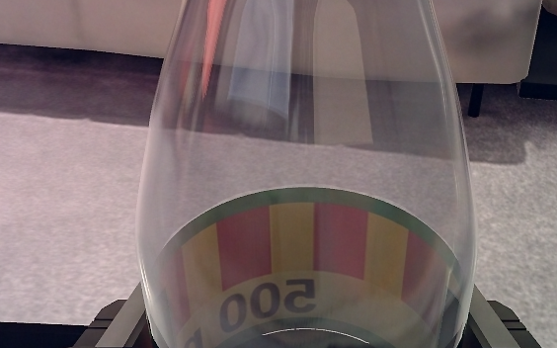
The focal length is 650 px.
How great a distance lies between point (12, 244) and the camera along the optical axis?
92.7cm

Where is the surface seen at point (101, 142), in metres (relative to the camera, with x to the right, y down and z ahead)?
(-0.313, -0.055, 1.152)

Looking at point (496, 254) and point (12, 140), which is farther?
point (12, 140)

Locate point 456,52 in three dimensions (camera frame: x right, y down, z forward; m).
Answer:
(0.309, -0.209, 1.112)

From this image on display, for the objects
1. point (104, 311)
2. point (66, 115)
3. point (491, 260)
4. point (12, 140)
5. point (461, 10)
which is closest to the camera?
point (104, 311)

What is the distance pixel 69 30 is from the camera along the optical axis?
123.9 centimetres

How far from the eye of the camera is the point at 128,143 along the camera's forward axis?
1.15m

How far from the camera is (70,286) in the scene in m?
0.86

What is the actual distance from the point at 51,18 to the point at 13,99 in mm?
185

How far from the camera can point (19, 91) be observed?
132.0cm

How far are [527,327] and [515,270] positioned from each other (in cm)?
10.2

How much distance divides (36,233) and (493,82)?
2.587ft

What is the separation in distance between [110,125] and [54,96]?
178mm

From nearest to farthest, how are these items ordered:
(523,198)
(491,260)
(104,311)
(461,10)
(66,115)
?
(104,311) → (491,260) → (523,198) → (461,10) → (66,115)

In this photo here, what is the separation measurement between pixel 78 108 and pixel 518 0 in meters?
0.82

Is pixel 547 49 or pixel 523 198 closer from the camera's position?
pixel 523 198

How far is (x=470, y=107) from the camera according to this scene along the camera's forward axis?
120.2 cm

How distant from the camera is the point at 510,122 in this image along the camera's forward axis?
119.1cm

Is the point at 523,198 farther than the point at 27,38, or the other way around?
the point at 27,38

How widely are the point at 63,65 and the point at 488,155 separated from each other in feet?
2.98

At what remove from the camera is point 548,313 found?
2.624 feet

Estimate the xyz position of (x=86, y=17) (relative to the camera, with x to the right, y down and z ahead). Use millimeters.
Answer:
(-359, -293, 1217)

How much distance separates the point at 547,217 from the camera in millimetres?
958
